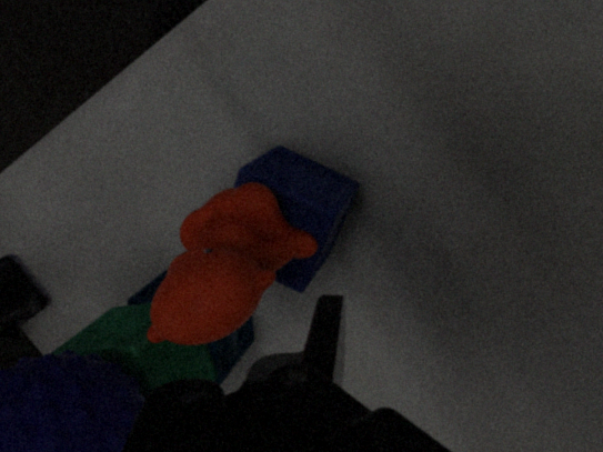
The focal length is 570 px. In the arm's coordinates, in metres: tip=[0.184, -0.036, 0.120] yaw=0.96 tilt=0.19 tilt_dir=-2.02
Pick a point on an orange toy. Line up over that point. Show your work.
Orange toy: pixel (223, 268)
Spot straight below the gripper: (495, 170)
Offset right in the picture ≈ -0.107 m
Offset up in the picture ≈ -0.019 m
Picture right, in the arm's axes = (cos(yaw), sin(yaw)) = (cos(0.96), sin(0.96)) = (0.574, 0.819)
Picture up, in the arm's axes = (-sin(yaw), cos(yaw)) = (-0.819, 0.574)
Move = offset right × picture right + offset up × picture up = -0.107 × (0.574, 0.819) + (-0.019) × (-0.819, 0.574) = (-0.046, -0.099) m
Target = tip + move = (0.184, -0.036) + (-0.046, -0.099) = (0.138, -0.135) m
Length of the move = √((-0.046)² + (-0.099)²) = 0.109 m
Already lined up (within 0.02 m)? 0.109 ≥ 0.02, so no
